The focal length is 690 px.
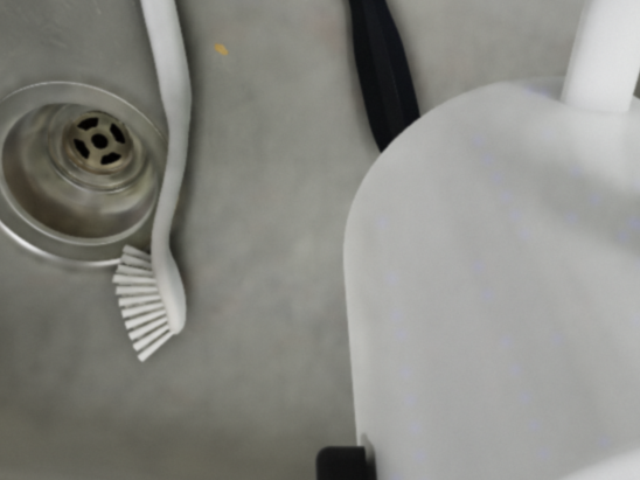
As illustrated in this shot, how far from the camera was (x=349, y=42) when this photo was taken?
1.118 feet

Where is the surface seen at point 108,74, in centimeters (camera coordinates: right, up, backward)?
(-10.8, 8.4, -34.9)

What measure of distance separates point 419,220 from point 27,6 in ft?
0.93

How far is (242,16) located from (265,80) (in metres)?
0.03

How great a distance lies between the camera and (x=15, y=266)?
409 millimetres

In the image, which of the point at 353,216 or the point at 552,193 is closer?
the point at 552,193

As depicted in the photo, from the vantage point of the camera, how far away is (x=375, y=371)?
0.11 metres

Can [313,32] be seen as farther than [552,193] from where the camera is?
Yes

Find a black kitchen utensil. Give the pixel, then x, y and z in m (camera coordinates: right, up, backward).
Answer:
(375, 72), at (0.027, 0.081, -0.336)

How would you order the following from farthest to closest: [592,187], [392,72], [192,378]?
[192,378]
[392,72]
[592,187]

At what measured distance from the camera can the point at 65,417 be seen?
1.541 ft

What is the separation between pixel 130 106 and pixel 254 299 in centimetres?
13.8

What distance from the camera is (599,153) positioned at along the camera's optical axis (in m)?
0.11

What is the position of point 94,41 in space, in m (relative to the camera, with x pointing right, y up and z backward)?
(-0.111, 0.098, -0.339)

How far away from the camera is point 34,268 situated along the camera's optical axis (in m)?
0.41

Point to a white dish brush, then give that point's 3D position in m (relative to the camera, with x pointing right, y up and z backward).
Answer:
(153,287), at (-0.094, -0.027, -0.390)

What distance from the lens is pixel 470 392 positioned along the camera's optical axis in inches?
3.28

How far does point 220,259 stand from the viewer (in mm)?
411

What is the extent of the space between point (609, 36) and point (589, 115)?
0.01 meters
